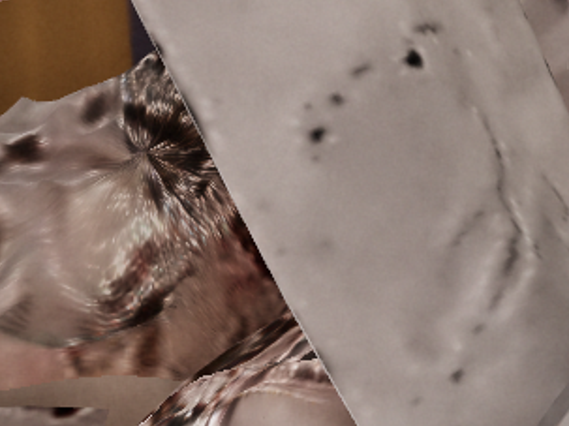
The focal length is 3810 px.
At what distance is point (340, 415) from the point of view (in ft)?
1.131

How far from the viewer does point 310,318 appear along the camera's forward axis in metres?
0.341

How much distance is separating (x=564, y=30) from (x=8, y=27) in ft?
0.222

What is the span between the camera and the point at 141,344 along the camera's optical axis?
37.9cm

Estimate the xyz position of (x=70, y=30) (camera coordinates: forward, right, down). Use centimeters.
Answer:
(43.5, -2.4, -2.1)

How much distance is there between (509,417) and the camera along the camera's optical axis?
1.100 ft

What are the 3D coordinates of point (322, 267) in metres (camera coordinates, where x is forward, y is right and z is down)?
(0.344, 0.003, 0.005)

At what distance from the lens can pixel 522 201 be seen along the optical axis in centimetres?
35.1

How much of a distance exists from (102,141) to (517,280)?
0.059 meters

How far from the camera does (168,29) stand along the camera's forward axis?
35.6 centimetres

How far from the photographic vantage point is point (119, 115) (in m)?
0.389

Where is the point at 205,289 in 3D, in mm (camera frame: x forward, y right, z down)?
(381, -8, 8)

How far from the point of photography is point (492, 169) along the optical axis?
1.154 ft

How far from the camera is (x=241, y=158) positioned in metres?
0.349
